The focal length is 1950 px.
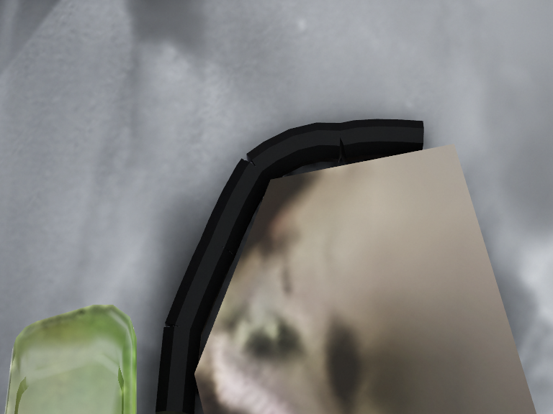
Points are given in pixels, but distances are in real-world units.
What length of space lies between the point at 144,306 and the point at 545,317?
0.18m

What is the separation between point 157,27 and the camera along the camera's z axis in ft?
2.99

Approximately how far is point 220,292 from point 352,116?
0.336ft

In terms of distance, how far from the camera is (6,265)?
87.9cm

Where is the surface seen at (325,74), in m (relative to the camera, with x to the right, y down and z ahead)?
(0.023, -0.062, 0.903)

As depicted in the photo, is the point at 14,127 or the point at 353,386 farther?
the point at 14,127

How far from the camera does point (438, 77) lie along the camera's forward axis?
2.958 feet

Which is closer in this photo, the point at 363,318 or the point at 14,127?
the point at 363,318

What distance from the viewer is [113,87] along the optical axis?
2.964ft

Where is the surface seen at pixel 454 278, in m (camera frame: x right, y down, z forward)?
(0.078, 0.031, 0.848)

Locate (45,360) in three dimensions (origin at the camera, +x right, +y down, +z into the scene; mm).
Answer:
(-96, 64, 810)

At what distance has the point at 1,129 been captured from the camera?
2.947ft

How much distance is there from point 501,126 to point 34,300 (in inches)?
8.92

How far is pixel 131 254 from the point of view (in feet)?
2.88

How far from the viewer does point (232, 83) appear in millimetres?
903

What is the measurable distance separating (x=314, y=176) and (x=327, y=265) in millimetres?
41

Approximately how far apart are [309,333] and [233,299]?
36 mm

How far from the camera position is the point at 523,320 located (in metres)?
0.87

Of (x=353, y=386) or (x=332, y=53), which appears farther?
(x=332, y=53)

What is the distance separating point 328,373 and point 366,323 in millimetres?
28

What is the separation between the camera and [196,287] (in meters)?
0.85
